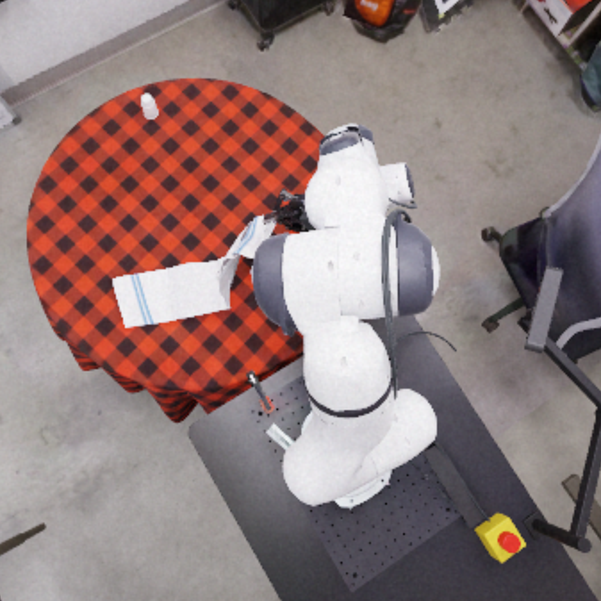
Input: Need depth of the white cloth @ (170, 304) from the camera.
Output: About 1.35 metres
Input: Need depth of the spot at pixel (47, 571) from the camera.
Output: About 1.87 metres
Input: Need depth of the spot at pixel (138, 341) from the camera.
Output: About 1.33 metres
